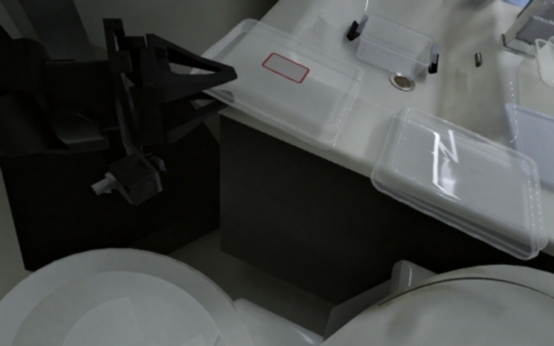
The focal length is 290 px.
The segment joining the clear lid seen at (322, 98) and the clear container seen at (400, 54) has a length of 415 mm.
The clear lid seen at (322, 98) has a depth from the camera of 284 mm.
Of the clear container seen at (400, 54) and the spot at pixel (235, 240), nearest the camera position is the clear container seen at (400, 54).
